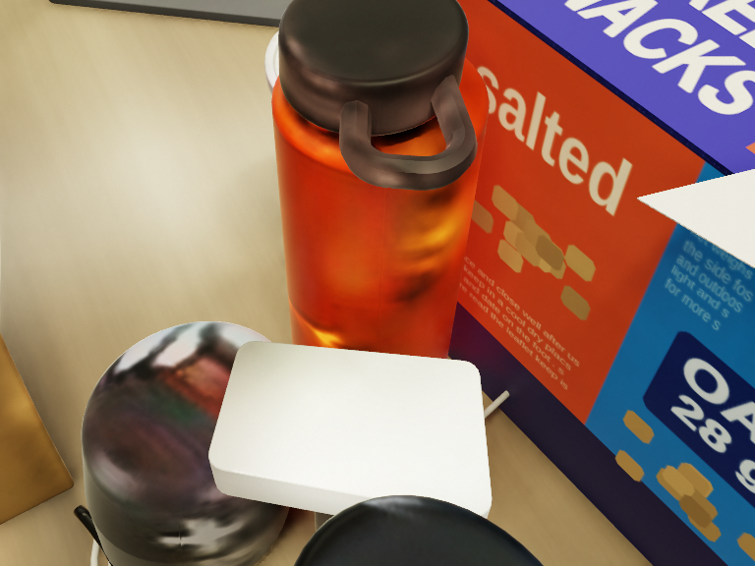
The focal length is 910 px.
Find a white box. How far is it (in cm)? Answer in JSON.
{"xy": [429, 415], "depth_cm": 35.0}
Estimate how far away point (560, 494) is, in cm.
47.6
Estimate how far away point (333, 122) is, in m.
0.311
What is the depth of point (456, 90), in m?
0.303
